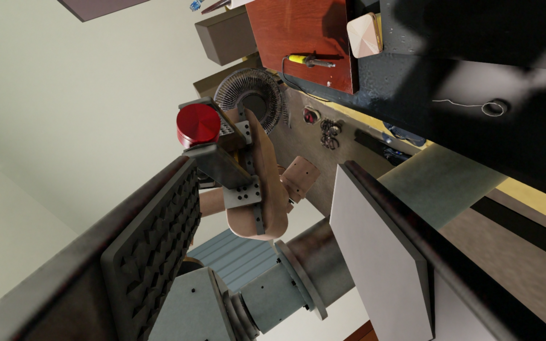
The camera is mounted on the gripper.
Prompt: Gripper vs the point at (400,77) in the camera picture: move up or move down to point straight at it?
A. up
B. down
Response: A.

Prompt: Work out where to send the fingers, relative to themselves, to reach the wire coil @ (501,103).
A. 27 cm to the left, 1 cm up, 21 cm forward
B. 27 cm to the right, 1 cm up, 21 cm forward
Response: B.

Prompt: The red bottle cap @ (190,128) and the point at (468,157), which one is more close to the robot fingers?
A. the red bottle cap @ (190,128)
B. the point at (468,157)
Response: A.

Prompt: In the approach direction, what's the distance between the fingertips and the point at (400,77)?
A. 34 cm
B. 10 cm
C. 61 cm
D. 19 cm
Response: A.

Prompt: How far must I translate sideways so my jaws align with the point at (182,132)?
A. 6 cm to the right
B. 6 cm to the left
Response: B.

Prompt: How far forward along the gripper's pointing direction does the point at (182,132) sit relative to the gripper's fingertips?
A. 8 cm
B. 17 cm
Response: A.

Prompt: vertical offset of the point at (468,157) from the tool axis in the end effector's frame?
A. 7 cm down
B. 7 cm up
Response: A.

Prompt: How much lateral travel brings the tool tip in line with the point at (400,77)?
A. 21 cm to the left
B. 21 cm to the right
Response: B.

